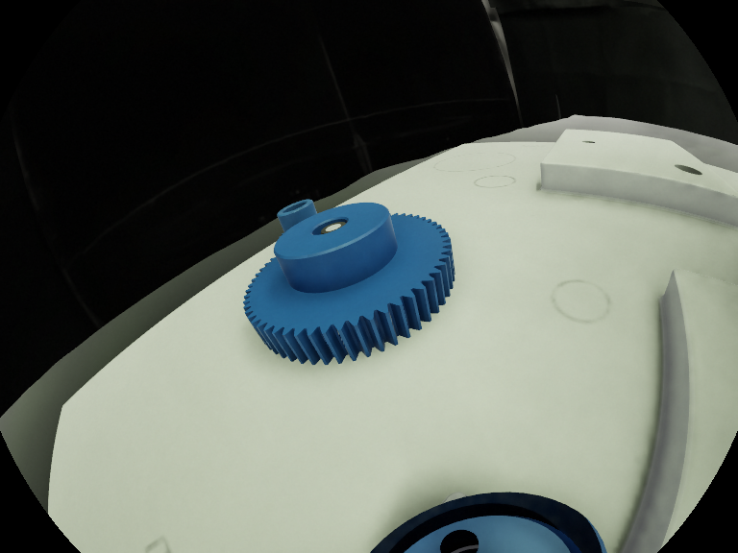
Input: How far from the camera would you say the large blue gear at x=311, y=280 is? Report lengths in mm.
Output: About 64 millimetres from the camera.
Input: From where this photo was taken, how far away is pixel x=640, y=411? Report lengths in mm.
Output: 25 millimetres, roughly.
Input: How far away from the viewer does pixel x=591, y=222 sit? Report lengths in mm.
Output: I'd estimate 73 millimetres.
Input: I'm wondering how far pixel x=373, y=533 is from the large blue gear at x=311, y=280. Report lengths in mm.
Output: Roughly 53 millimetres in a straight line.
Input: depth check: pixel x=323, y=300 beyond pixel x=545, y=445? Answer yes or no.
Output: Yes
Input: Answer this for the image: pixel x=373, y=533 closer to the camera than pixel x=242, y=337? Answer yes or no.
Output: Yes
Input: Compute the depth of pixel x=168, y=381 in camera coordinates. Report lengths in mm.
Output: Pixel x=168, y=381 sits about 65 millimetres away.
